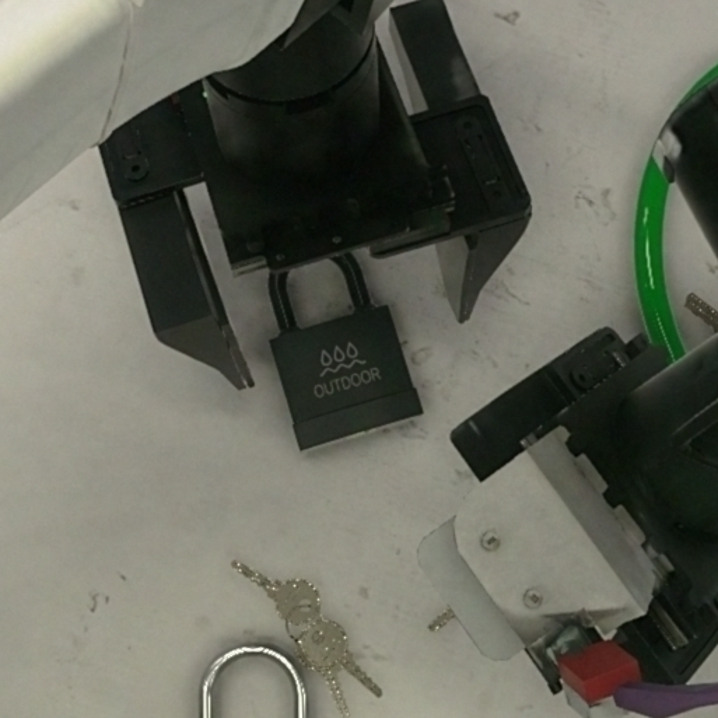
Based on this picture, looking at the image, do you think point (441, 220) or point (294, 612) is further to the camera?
point (294, 612)

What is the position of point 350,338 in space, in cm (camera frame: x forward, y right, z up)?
(57.4, -0.4, 0.9)

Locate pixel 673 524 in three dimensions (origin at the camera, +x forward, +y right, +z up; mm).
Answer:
(435, 101, -53)

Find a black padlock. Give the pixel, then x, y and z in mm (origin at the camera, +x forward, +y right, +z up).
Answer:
(343, 395), at (570, -7, -16)

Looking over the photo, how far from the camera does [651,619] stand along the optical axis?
429 mm

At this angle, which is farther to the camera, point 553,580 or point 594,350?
point 594,350

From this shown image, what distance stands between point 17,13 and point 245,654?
38.5 centimetres

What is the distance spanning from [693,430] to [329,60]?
0.502 feet

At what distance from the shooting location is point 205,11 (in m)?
0.274

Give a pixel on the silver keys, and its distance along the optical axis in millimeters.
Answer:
(289, 601), 580 millimeters

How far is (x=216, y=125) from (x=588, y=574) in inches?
7.51

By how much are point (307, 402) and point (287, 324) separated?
0.036 m

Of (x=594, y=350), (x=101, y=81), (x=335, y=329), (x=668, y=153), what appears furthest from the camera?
(x=335, y=329)

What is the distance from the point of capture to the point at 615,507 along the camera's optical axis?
43.2 centimetres

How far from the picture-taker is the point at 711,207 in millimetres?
417

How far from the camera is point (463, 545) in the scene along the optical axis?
0.385 meters

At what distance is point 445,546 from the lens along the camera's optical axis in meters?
0.390

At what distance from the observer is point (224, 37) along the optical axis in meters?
0.290

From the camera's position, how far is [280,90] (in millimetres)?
401
